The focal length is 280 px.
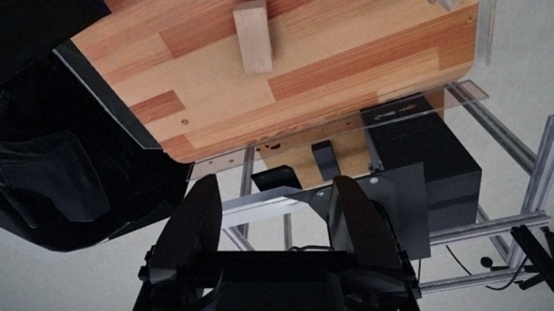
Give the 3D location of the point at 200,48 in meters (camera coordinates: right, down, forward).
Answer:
(-0.082, -0.114, 0.303)

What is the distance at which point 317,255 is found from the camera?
0.337 feet

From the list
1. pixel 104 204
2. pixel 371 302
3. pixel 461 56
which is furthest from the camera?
pixel 104 204

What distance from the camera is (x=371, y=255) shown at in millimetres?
93

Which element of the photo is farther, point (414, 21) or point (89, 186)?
point (89, 186)

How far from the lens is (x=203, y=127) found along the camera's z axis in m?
0.37

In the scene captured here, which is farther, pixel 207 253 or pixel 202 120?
pixel 202 120

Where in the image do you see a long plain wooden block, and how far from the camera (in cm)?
[254, 55], 27.9 cm

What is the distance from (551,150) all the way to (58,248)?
648mm

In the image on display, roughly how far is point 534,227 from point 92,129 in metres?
0.72

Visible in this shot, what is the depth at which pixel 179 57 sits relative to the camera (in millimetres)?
309

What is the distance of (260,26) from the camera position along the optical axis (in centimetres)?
26.1

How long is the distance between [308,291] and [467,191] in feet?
2.02

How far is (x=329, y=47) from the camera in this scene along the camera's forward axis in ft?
0.99

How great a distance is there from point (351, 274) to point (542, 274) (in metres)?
0.53

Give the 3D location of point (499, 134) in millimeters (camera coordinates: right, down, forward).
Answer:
(401, -38, 511)

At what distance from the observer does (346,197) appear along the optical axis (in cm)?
11.7

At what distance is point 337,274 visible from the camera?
85mm
